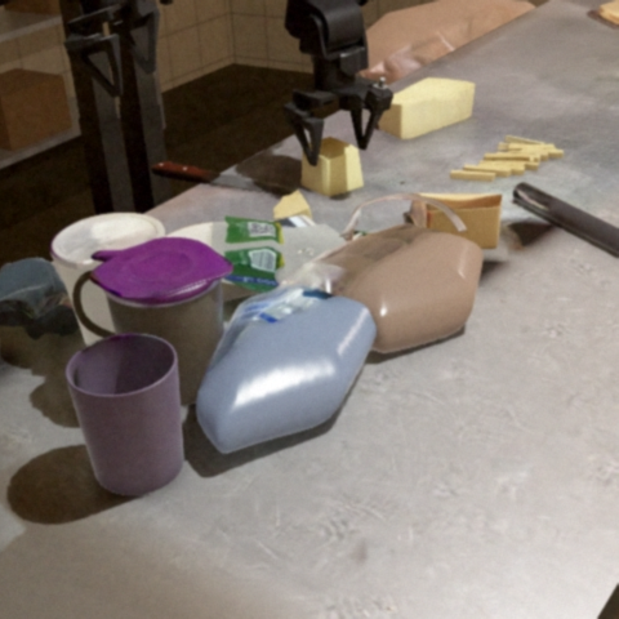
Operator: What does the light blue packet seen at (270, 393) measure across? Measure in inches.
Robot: 5
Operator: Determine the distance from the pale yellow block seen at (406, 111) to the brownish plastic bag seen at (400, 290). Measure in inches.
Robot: 23
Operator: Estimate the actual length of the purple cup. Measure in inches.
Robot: 5
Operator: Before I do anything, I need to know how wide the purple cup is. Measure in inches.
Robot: 3
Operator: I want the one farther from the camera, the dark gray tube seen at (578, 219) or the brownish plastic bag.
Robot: dark gray tube
